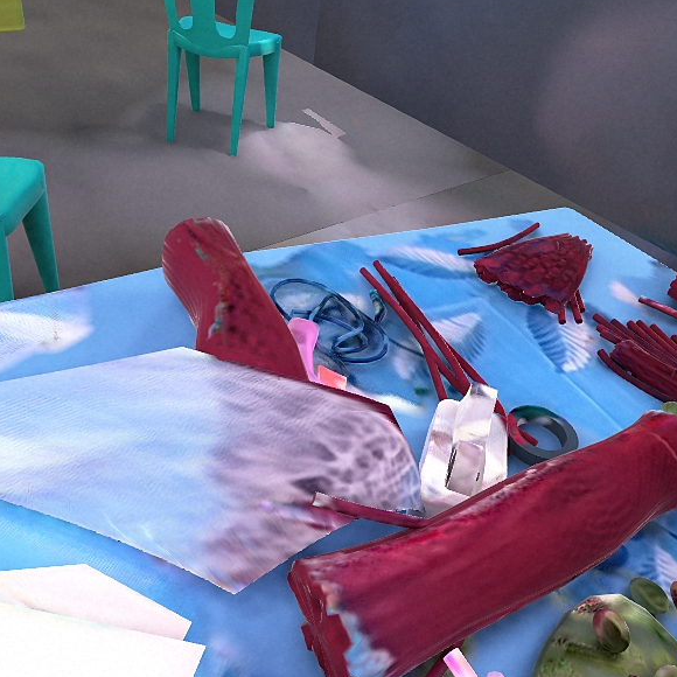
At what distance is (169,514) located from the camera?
365 millimetres

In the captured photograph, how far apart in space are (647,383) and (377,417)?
0.323 metres

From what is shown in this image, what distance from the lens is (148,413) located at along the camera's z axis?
40.9 cm

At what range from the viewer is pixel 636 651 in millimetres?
352

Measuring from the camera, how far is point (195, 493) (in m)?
0.371

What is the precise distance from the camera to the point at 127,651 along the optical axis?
10.41 inches

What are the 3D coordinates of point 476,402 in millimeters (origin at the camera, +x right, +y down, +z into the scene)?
(98, 45, 450)

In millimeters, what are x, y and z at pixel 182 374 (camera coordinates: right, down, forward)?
(-104, 24, 428)

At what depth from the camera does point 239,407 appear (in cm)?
40.2

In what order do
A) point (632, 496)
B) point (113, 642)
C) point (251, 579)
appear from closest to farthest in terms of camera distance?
point (113, 642)
point (251, 579)
point (632, 496)

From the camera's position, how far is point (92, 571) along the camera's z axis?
301mm

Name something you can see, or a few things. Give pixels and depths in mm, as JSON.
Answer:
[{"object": "thin dark red rods", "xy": [407, 312], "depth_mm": 609}, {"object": "pale angular sheet", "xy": [146, 440], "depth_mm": 396}]

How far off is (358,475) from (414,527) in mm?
43

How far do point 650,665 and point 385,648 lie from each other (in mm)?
154

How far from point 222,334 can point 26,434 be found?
14.0cm

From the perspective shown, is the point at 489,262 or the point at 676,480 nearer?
the point at 676,480

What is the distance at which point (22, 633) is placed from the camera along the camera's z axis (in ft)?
0.863
